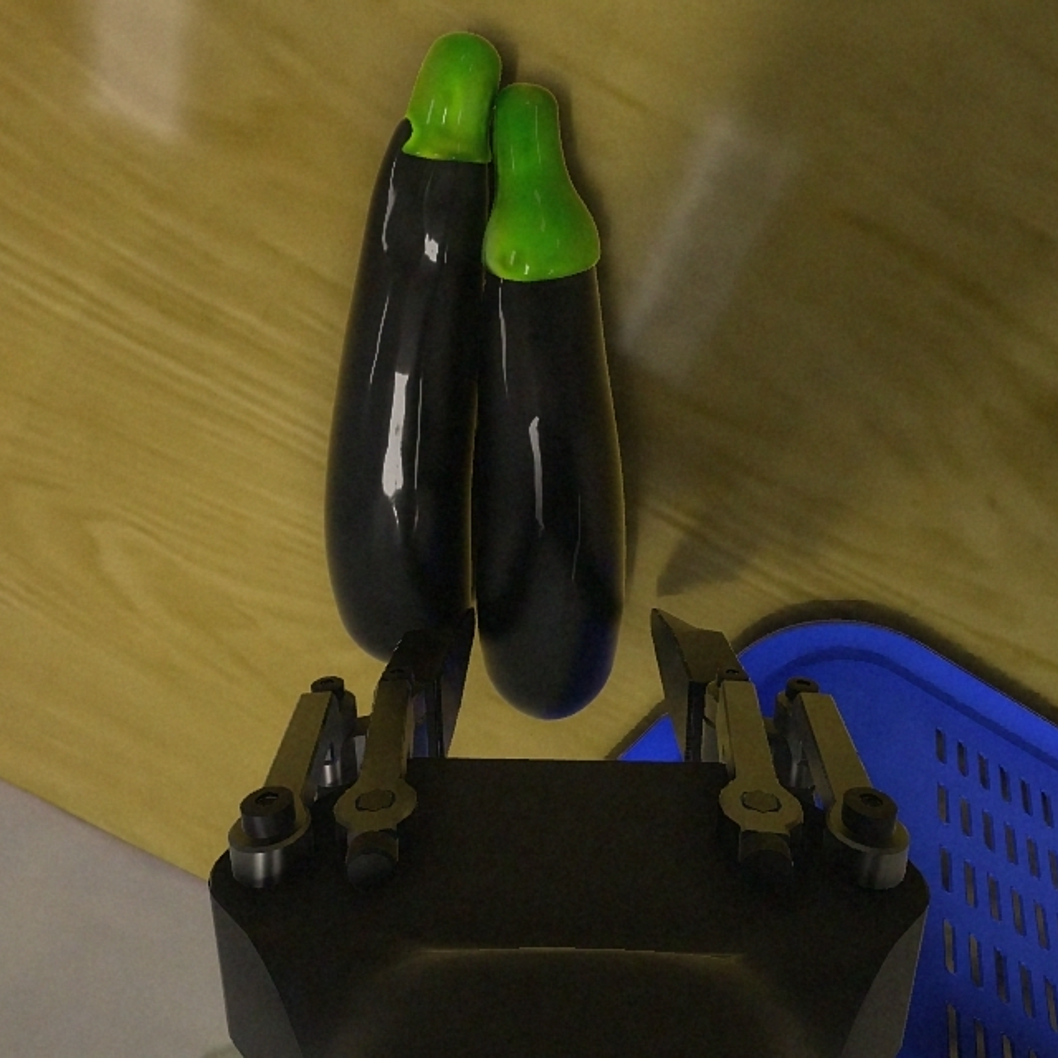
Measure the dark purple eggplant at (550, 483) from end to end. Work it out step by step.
True span: about 15.4 cm
Edges: (550, 91), (550, 720)
Span in pixels = 720 - 91 = 629 px
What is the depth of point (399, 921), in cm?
8.1
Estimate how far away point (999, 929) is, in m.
0.165
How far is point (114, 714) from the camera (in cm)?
30.8
